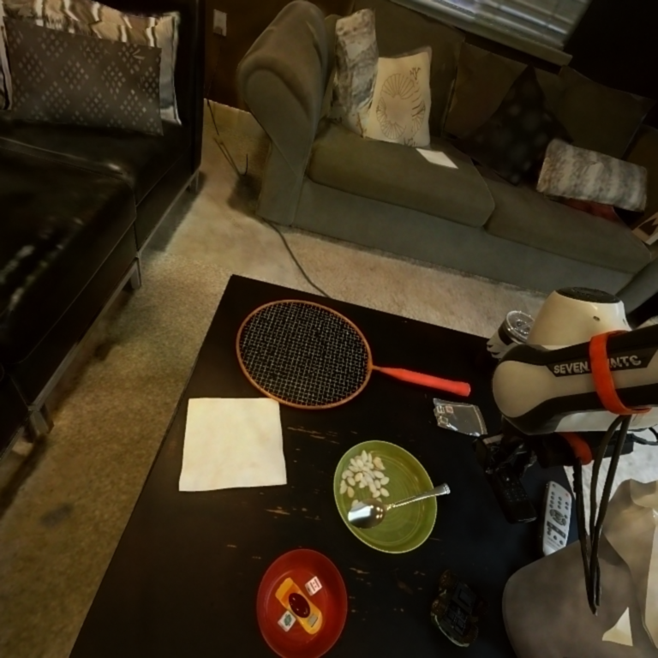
- What distance is there between point (491, 565) and the remote control located at (553, 530)?
A: 5.6 in
B: 2.7 in
C: 1.3 in
- A
- Could you check if the silver spoon located at (369, 514) is closer to the camera than 10 in?
A: Yes
B: No
- B
- I need to know: is the black remote located at (520, 511) over 15 in from the camera?
A: Yes
B: No
- A
- Report the point-to-point distance between the silver spoon located at (369, 514) and the black remote located at (520, 511).
A: 9.5 in
B: 20.8 in
- A
